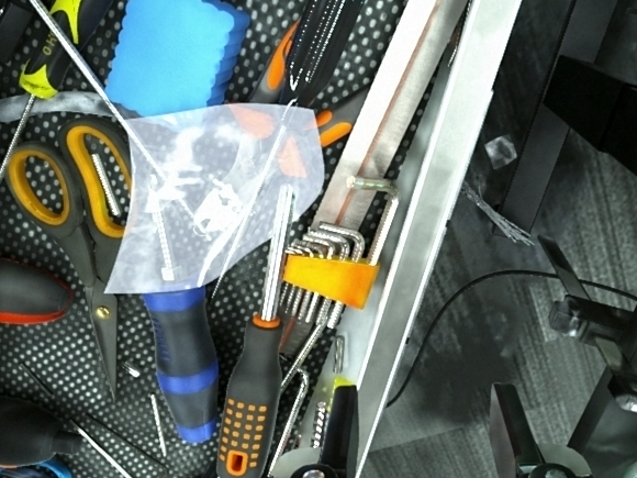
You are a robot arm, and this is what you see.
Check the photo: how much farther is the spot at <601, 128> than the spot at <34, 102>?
Roughly 14 inches

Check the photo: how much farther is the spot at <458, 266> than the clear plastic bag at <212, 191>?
Roughly 33 inches

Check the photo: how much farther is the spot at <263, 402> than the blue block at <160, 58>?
Roughly 2 inches

